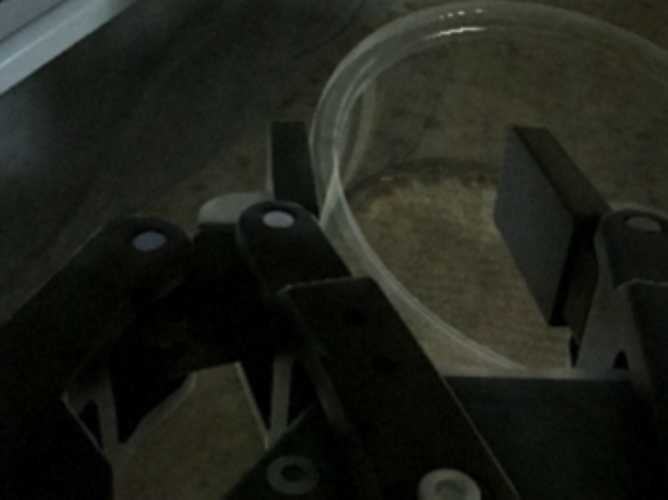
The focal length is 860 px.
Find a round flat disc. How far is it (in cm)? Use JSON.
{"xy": [459, 234], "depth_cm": 30.3}
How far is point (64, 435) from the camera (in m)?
0.086
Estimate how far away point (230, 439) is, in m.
0.260
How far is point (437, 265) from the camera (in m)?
0.294
